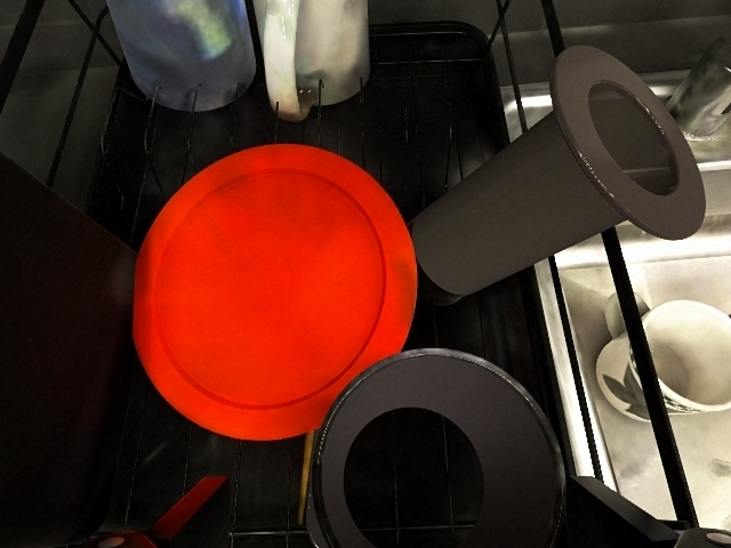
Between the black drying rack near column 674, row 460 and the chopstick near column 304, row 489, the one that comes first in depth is the black drying rack.
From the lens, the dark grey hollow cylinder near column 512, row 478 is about 16.7 centimetres away.
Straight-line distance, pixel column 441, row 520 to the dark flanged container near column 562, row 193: 18.1 centimetres.
